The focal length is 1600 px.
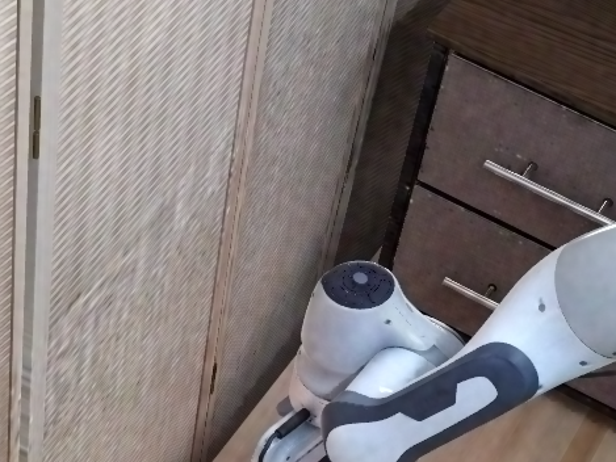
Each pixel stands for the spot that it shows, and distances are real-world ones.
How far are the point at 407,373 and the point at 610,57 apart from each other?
1.731 feet

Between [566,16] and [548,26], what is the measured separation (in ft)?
0.114

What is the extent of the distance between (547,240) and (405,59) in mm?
370

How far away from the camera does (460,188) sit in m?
1.930

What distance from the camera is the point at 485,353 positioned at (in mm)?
1361

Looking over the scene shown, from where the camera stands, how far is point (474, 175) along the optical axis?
6.251 feet

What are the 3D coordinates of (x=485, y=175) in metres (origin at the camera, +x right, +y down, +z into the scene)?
(0.210, -0.066, 1.897)

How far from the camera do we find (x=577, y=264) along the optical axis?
1318 millimetres

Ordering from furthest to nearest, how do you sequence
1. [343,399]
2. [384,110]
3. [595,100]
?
[384,110], [595,100], [343,399]

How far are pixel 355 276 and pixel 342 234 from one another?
0.792 m

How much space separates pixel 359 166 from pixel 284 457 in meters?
0.711

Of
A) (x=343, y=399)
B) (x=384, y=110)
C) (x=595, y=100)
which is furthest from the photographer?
(x=384, y=110)

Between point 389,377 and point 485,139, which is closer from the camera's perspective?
point 389,377

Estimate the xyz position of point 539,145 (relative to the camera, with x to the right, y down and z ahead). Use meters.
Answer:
(0.265, -0.099, 1.828)

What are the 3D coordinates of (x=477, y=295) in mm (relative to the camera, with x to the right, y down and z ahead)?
(210, 81, 1982)

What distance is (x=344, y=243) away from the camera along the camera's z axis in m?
2.347

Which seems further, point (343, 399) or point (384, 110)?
point (384, 110)

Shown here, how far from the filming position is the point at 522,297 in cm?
136.2

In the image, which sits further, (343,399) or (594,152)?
(594,152)

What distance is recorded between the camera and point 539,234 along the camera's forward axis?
1.910 m

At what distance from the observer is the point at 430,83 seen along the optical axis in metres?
1.856

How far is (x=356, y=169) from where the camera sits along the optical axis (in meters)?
2.230

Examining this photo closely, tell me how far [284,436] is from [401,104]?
743 millimetres
